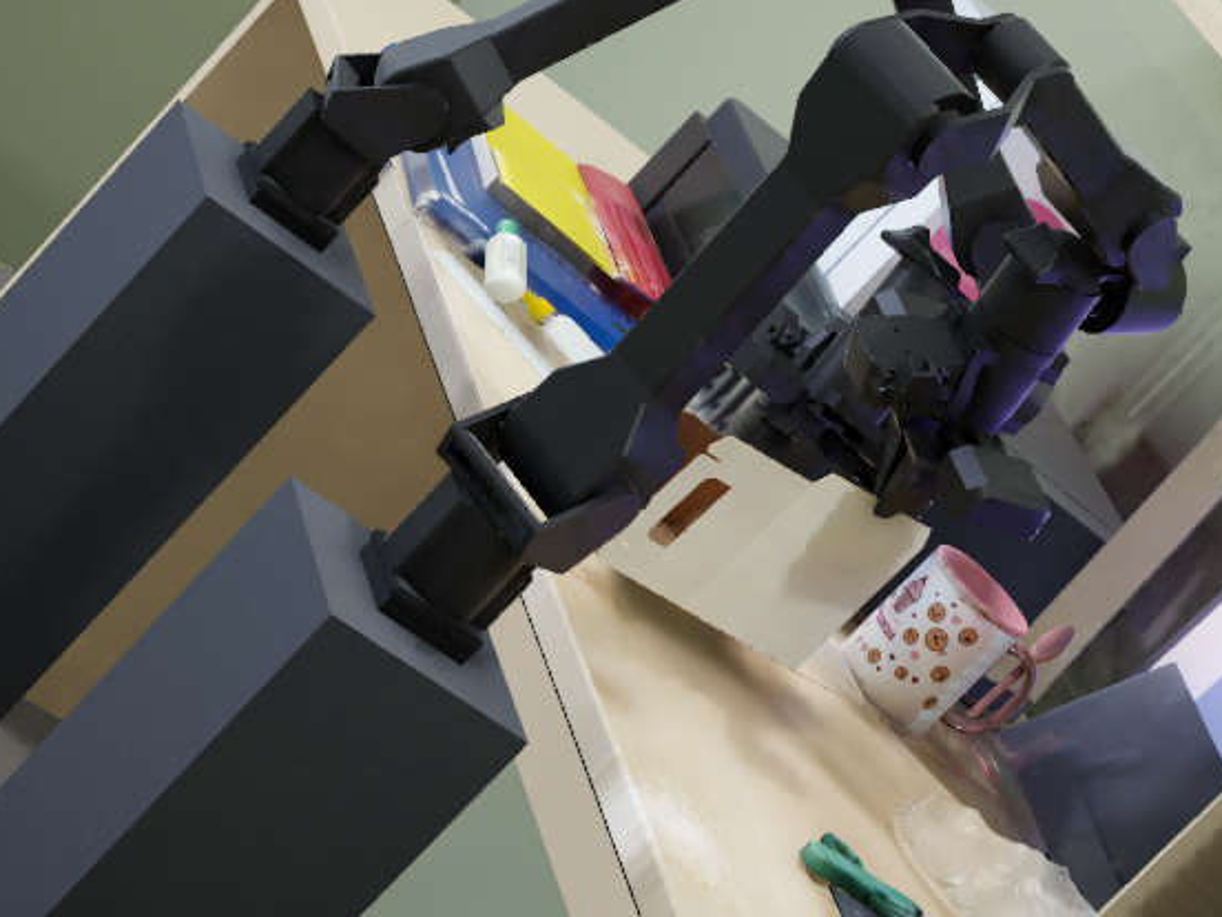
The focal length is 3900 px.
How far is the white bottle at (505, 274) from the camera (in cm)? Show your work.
Physical size ≈ 5.0 cm
Edges: (505, 233), (505, 303)
Size in pixels = 303 − 233 = 70 px
Distance = focal length × physical size / size in pixels = 3900 × 5.0 / 70 = 278.6 cm
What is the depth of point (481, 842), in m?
3.390
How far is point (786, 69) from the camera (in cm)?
372.6
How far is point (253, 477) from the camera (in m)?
3.481
